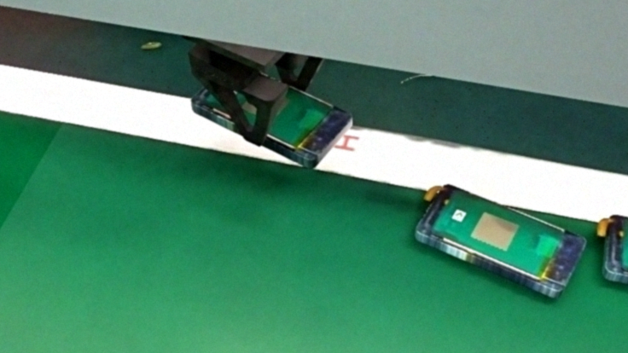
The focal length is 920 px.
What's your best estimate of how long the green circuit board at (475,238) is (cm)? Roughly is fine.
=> 11 centimeters
